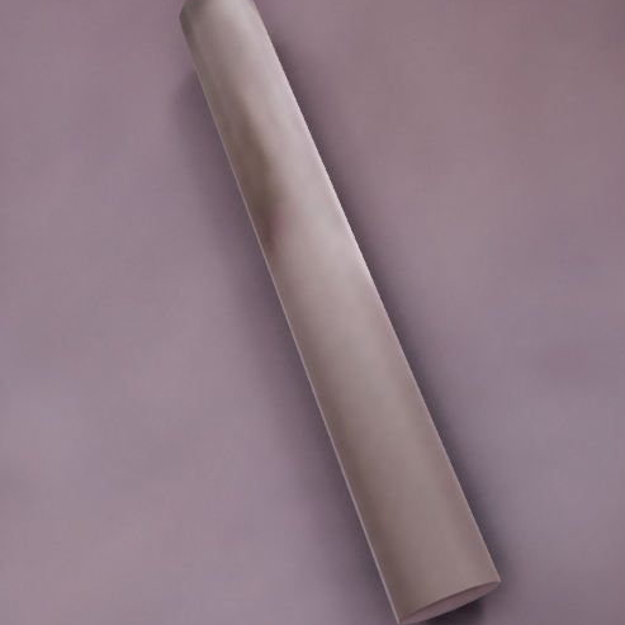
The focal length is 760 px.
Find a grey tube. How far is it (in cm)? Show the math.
Location: (334, 292)
Edges: (285, 315), (373, 283)
Size in pixels = √((373 - 285)² + (315 - 283)²) = 94 px
True size ≈ 2.5 cm
Distance from the camera = focal length · true size / size in pixels = 760 · 2.5 / 94 = 20.2 cm
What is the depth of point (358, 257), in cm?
20.5
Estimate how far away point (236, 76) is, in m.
0.224
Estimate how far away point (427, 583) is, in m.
0.166
